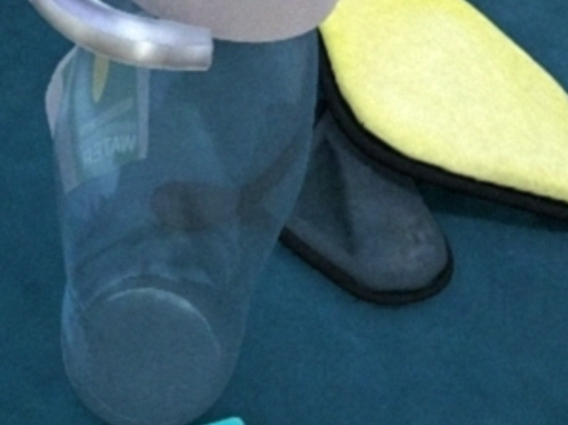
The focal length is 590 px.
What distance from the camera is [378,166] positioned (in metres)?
0.264

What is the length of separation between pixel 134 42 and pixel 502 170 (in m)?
0.232

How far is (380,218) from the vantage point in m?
0.252

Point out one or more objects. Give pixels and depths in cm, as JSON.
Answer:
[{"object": "clear bottle", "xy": [216, 153], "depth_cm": 8.3}]

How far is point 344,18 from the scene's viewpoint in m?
0.294

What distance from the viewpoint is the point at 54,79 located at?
4.11 inches

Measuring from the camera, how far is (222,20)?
66 millimetres

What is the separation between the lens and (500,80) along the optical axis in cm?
29.3

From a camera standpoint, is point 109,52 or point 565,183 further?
point 565,183

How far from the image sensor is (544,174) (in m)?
0.277

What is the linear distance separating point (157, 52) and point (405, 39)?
23.4 cm

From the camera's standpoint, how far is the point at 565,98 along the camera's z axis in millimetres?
320

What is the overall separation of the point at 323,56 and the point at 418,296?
12.4 cm

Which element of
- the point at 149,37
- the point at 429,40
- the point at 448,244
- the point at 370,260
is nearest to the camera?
the point at 149,37

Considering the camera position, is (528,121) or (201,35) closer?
(201,35)

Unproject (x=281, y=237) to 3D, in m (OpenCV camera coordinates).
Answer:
(-0.001, 0.010, 0.243)

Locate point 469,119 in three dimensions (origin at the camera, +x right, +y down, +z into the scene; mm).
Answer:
(84, -43, 269)
